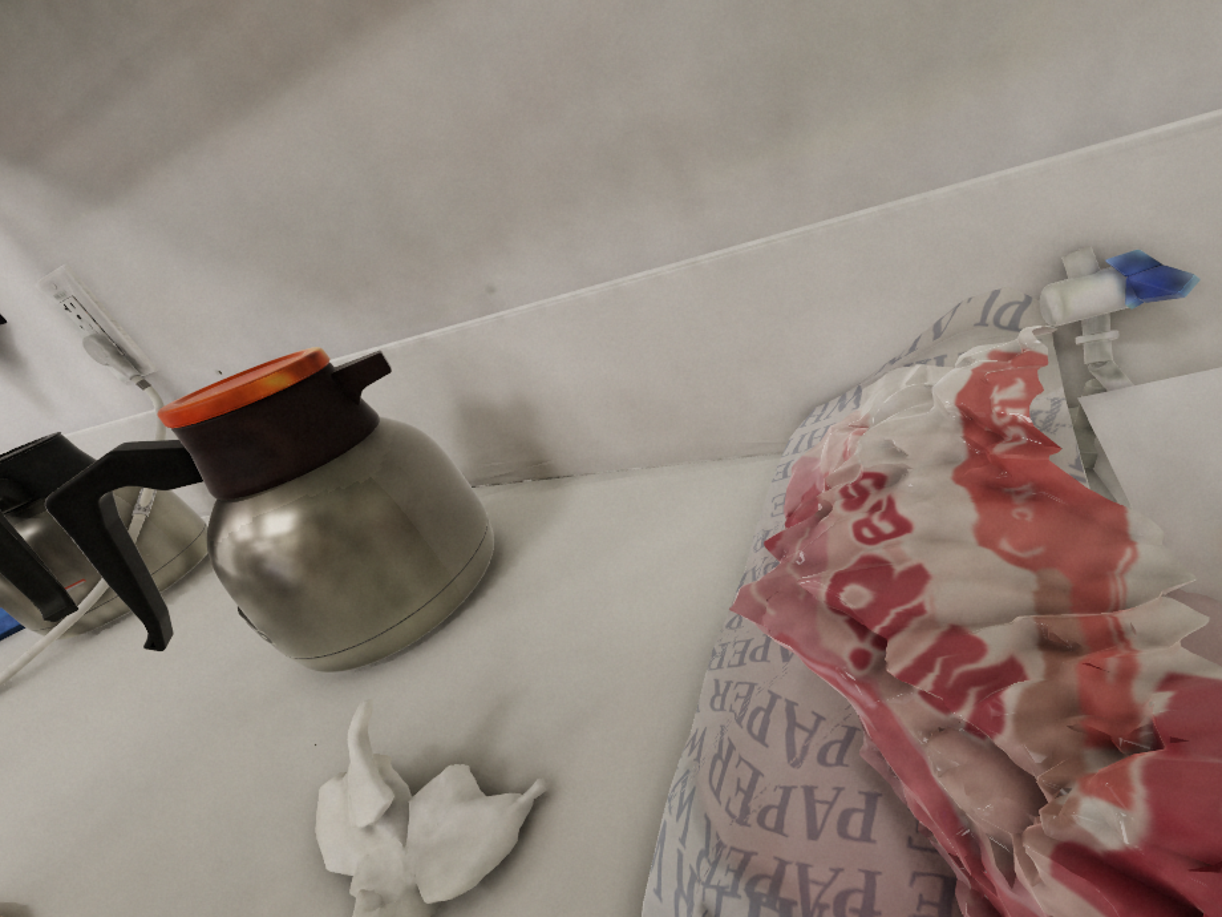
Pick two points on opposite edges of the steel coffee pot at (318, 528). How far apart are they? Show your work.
Real size ≈ 16.9 cm
Edges: (207, 420), (368, 664)
Size in pixels = sqrt((368 - 207)^2 + (664 - 420)^2) = 292 px
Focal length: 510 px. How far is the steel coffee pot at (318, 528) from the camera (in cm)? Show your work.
Depth = focal length * real size / size in pixels = 510 * 16.9 / 292 = 29.5 cm
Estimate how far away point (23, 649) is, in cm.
52.6
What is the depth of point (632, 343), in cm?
37.6
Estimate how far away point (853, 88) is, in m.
0.27
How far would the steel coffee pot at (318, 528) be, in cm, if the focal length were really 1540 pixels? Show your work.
Depth = focal length * real size / size in pixels = 1540 * 16.9 / 292 = 89.1 cm
